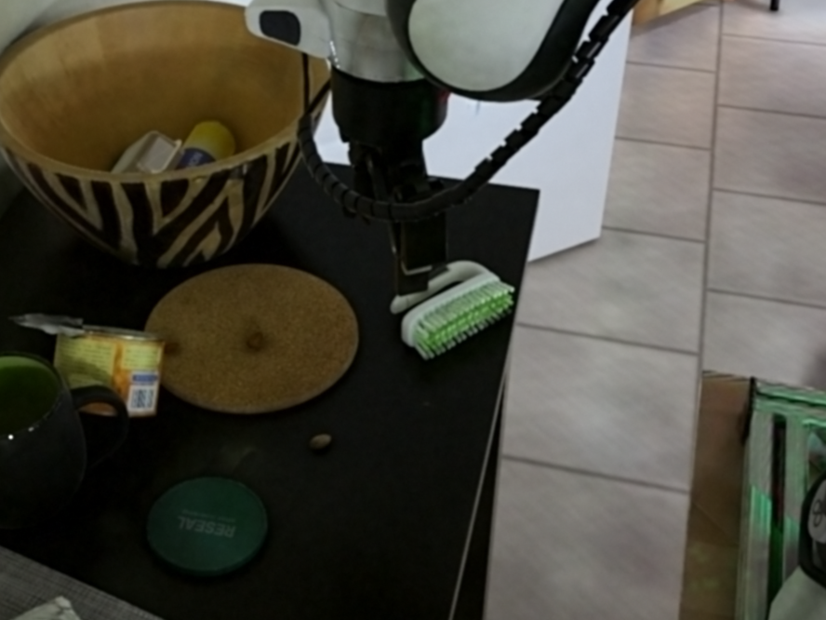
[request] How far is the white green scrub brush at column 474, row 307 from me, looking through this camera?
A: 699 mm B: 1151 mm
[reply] B: 1151 mm
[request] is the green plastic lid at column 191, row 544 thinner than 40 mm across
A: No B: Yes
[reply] A: No
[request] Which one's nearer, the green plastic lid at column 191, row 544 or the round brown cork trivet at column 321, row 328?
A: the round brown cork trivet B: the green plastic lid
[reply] B: the green plastic lid
